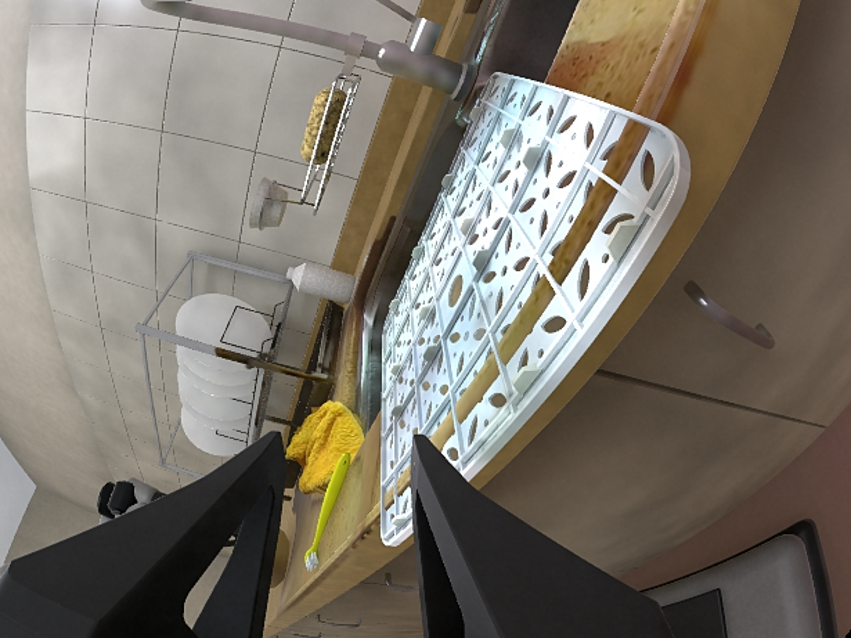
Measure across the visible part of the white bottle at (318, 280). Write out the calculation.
True size ≈ 11.7 cm
Edge pixels: (293, 274), (352, 290)
Size in pixels = √((352 - 293)² + (290 - 274)²) = 61 px
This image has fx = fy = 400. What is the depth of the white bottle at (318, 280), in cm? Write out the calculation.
Depth = focal length · true size / size in pixels = 400 · 11.7 / 61 = 76.7 cm
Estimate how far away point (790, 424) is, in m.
0.270
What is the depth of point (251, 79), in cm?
59.6
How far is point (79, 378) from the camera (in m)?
1.101
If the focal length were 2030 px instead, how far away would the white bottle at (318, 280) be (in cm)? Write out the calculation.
Depth = focal length · true size / size in pixels = 2030 · 11.7 / 61 = 389.4 cm
